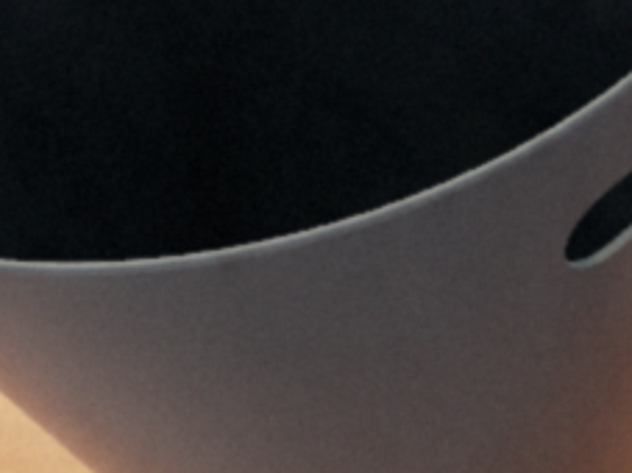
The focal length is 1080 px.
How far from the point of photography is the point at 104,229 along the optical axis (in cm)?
38.5

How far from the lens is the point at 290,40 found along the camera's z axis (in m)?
0.40

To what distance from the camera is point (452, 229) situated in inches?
6.39

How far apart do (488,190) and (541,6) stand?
22.5 centimetres

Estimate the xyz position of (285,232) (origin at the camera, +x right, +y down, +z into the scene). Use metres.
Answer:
(-0.012, -0.002, 0.466)

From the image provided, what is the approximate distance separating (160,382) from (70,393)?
2.4 cm

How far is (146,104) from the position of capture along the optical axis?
0.39 m

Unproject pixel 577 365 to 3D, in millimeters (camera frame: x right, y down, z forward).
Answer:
(53, 26, 218)

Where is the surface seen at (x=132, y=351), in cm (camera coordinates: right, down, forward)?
(-2.9, 1.8, 18.2)

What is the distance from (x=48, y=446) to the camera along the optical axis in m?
0.51

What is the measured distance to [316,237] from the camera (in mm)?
156

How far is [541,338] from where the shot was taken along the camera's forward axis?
201 mm

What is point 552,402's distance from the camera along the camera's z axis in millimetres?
224

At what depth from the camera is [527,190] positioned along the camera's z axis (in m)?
0.16

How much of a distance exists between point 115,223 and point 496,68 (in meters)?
0.15
